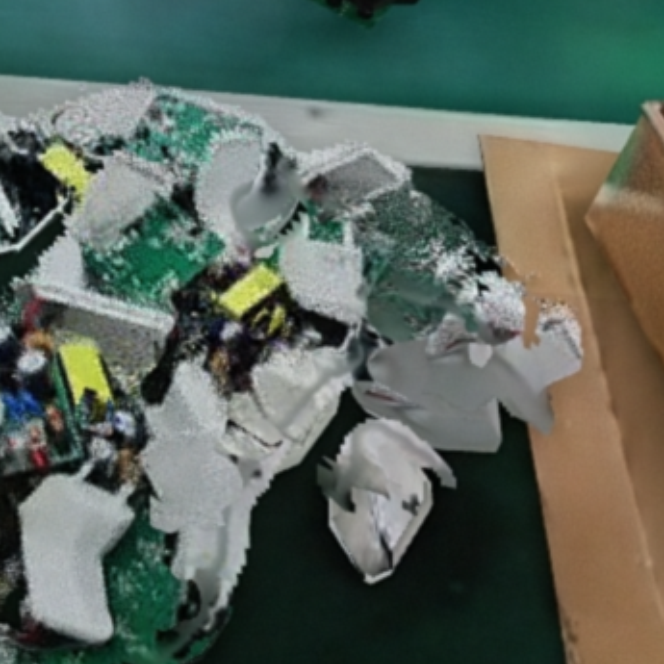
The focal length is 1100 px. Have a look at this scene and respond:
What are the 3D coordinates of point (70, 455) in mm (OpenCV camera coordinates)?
(-82, 39, 347)

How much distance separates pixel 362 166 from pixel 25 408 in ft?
0.61

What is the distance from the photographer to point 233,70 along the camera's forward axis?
55.8cm

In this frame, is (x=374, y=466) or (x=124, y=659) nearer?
(x=124, y=659)

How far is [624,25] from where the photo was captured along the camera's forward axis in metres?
0.63

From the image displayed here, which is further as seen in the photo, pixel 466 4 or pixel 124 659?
pixel 466 4

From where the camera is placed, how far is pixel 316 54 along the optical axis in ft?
1.89

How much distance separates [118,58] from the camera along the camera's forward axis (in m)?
0.55

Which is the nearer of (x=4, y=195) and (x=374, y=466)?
(x=374, y=466)

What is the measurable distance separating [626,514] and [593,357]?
0.255ft

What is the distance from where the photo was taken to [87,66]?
54.3 centimetres

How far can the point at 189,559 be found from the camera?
370 mm

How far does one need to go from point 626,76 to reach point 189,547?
378 millimetres

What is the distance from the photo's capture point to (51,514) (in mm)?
347

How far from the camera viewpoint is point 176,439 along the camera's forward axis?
1.229 feet

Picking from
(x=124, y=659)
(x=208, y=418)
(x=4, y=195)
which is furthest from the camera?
(x=4, y=195)

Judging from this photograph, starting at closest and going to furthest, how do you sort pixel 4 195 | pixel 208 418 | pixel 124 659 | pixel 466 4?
pixel 124 659, pixel 208 418, pixel 4 195, pixel 466 4

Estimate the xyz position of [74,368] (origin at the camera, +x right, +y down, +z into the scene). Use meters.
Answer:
(-0.085, 0.012, 0.367)

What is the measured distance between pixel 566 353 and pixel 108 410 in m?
0.17

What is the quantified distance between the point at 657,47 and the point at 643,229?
0.630 feet

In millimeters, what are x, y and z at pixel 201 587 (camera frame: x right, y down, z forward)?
(-44, 86, 366)

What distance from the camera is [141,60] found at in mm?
551

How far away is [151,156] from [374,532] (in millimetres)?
205
